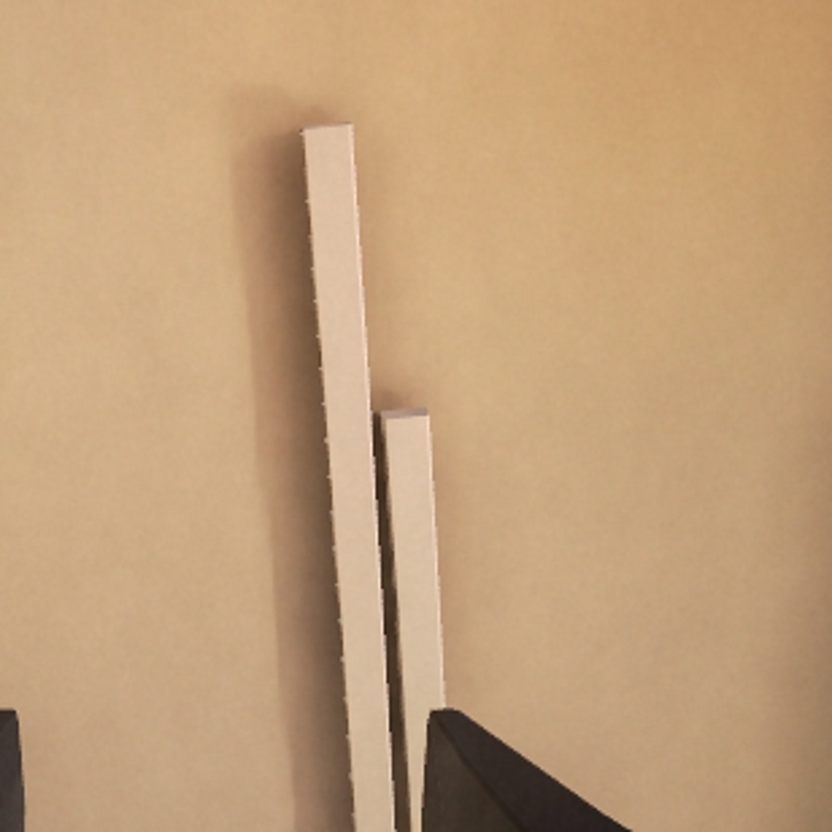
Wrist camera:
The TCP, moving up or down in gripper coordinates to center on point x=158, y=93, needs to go 0.058 m up.
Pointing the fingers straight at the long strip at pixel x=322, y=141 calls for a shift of 0.011 m to the right and 0.053 m up.
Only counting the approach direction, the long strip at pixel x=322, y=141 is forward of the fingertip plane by 0.048 m.
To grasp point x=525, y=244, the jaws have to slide right.
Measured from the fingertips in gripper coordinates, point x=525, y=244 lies 0.038 m to the right, 0.039 m up and 0.054 m forward.
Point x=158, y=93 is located 0.078 m from the end effector's fingertips.
